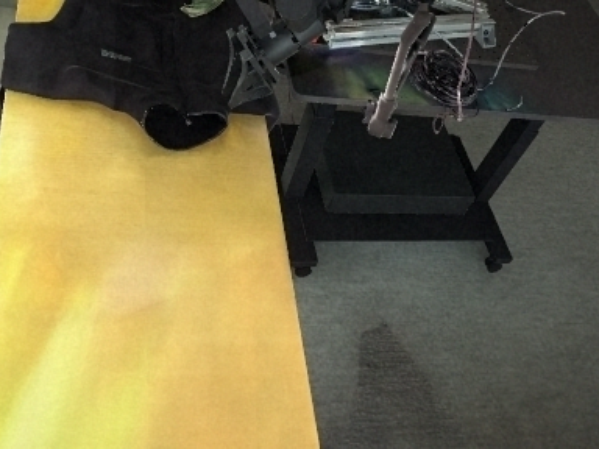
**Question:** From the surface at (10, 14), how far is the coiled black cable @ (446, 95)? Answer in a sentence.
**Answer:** The segment joining the surface at (10, 14) and the coiled black cable @ (446, 95) has a length of 1.63 metres.

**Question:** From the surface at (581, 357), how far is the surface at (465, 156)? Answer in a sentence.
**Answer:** The segment joining the surface at (581, 357) and the surface at (465, 156) has a length of 0.78 metres.

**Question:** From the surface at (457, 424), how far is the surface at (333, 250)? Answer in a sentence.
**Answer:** The segment joining the surface at (457, 424) and the surface at (333, 250) has a length of 0.63 metres.

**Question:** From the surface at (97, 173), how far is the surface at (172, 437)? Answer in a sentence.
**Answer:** The segment joining the surface at (97, 173) and the surface at (172, 437) has a length of 0.46 metres.

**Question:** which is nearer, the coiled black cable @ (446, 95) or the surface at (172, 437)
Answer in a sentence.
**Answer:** Checking the coiled black cable @ (446, 95) against the surface at (172, 437), the one with less depth is the surface at (172, 437).

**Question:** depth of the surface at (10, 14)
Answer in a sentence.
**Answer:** The range from the camera to the surface at (10, 14) is 2.29 metres.

